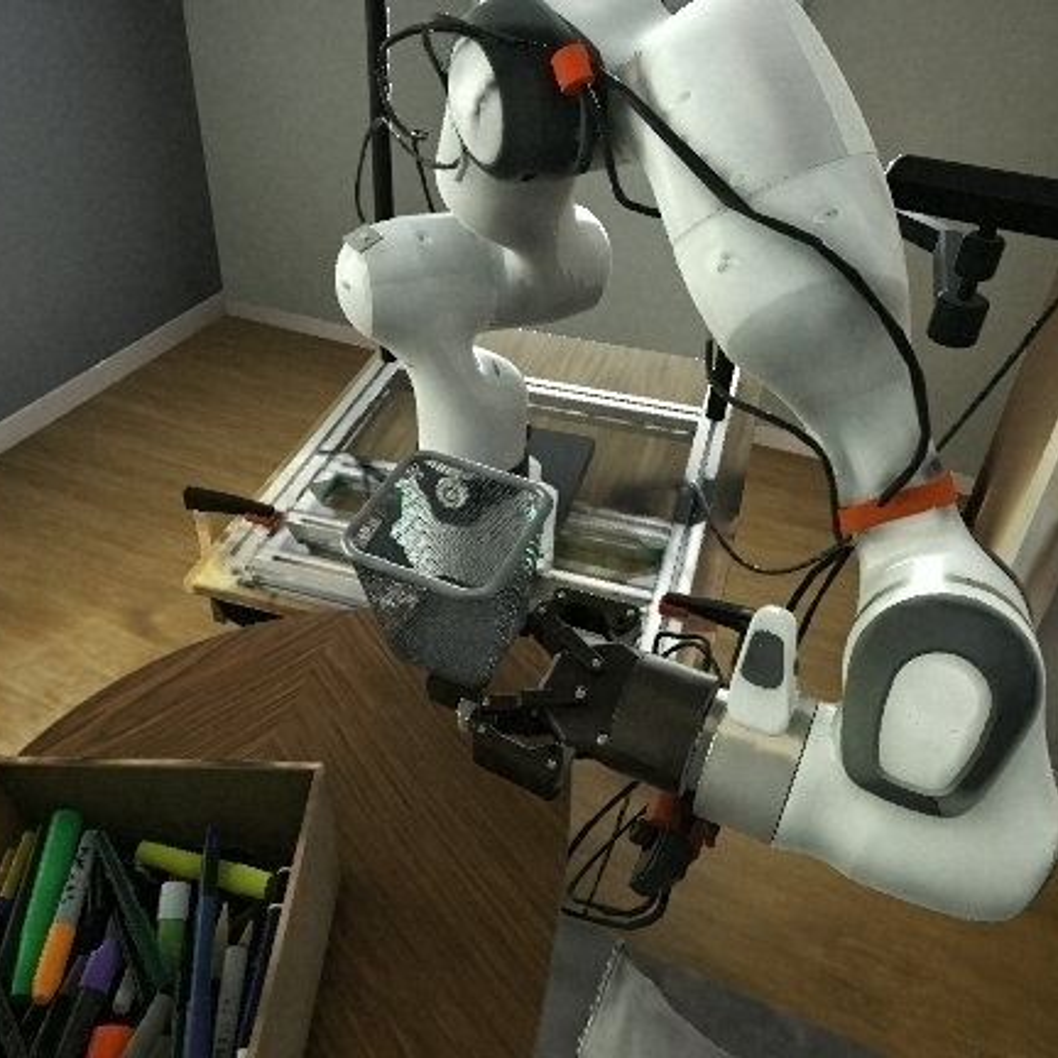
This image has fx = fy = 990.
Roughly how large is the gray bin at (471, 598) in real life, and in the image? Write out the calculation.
Actual size ≈ 13.3 cm
Edges: (407, 663), (470, 463)
Size in pixels = √((470 - 407)² + (663 - 463)²) = 210 px
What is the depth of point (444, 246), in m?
0.85
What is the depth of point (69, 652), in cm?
223.0
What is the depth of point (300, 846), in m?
0.52
